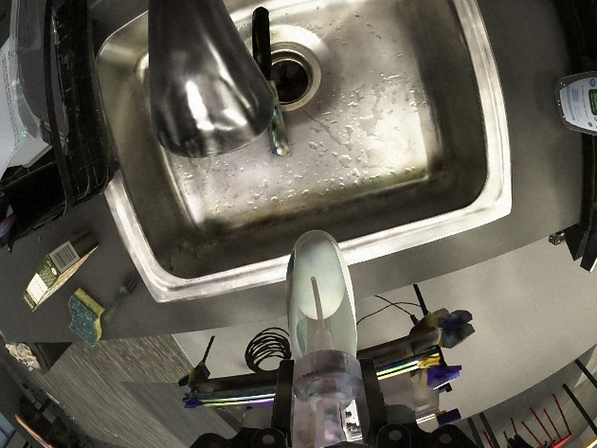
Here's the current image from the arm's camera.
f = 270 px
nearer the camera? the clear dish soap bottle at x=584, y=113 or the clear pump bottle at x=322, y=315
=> The clear pump bottle
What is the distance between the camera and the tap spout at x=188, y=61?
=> 97 millimeters
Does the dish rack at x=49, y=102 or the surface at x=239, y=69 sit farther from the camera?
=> The dish rack at x=49, y=102
